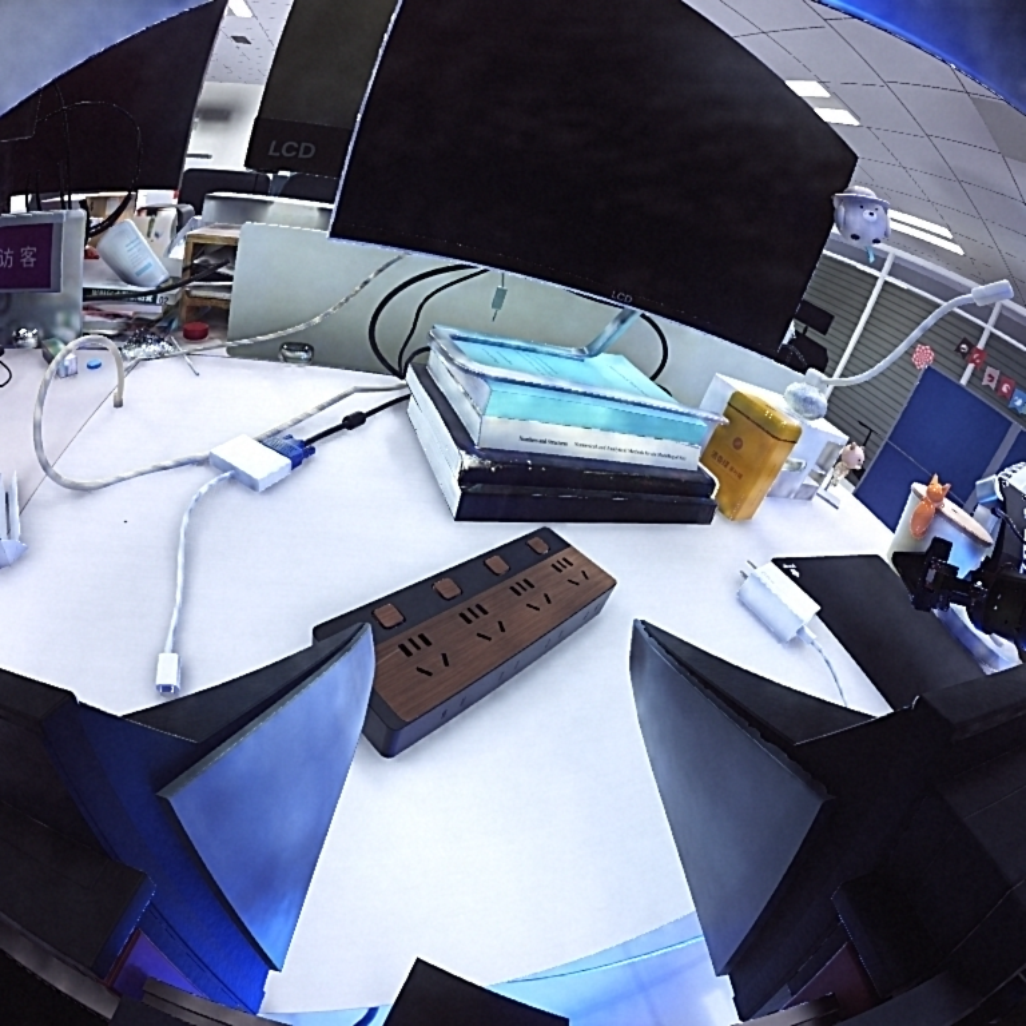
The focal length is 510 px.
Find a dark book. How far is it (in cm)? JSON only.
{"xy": [509, 502], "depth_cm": 39.6}
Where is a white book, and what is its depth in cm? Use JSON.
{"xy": [544, 433], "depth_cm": 41.4}
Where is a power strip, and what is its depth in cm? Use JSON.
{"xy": [501, 607], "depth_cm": 28.1}
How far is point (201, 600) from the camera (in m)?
0.246
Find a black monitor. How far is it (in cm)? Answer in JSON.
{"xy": [679, 160], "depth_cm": 35.7}
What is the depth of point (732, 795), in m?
0.054
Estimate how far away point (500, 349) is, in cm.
47.7
